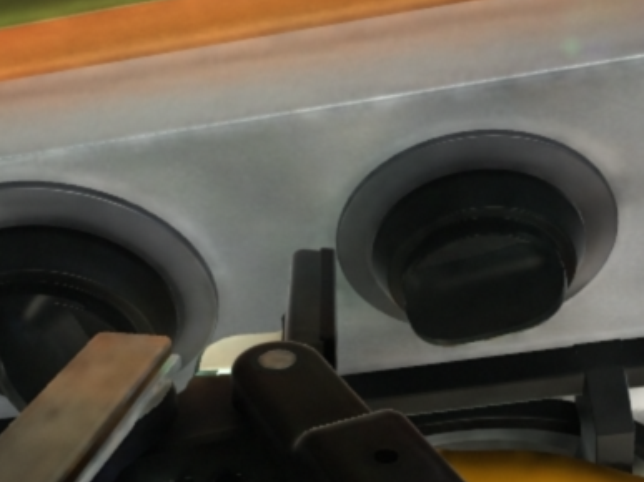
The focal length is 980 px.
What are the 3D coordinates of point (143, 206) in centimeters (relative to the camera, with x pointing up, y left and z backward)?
(0.6, 3.1, -17.4)

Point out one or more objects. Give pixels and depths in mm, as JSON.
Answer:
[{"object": "stove knob", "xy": [461, 271], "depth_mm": 167}]

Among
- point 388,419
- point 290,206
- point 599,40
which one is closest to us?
point 388,419

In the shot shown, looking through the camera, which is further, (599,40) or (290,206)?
(290,206)

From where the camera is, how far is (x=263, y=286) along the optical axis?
0.189 m

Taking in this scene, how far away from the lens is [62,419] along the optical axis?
0.103 m

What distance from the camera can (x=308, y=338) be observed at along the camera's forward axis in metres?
0.133

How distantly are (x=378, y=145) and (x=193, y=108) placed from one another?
3.1 cm

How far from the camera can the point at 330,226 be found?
17.7 centimetres

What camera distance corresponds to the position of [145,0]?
160 millimetres

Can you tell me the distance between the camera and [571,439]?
0.227 metres

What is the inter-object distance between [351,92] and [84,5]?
4.7cm

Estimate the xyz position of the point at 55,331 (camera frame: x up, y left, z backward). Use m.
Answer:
(-0.016, 0.046, -0.173)

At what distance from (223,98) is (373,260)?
0.040 metres

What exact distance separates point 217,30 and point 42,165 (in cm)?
3.7

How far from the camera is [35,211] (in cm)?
17.1

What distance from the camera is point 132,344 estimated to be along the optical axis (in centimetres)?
11.9

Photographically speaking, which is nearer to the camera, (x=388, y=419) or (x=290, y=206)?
(x=388, y=419)
